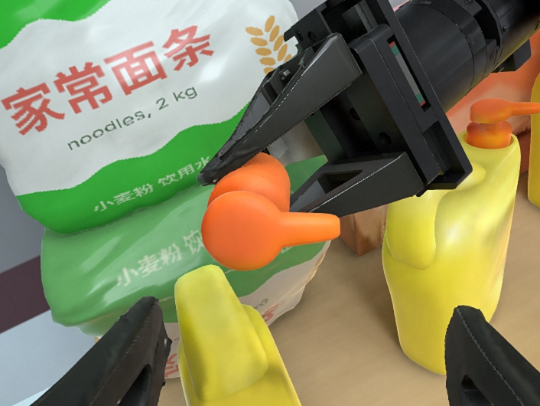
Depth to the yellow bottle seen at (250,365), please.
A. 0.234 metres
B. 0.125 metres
A
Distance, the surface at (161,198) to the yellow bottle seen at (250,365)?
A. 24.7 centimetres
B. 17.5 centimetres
B
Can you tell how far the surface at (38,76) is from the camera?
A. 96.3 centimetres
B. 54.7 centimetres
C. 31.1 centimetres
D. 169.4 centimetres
C
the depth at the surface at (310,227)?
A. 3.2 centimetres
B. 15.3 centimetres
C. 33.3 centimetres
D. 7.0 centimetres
B
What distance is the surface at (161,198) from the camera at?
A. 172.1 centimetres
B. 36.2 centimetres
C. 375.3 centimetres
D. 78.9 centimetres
B
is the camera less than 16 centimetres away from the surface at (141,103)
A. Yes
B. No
B
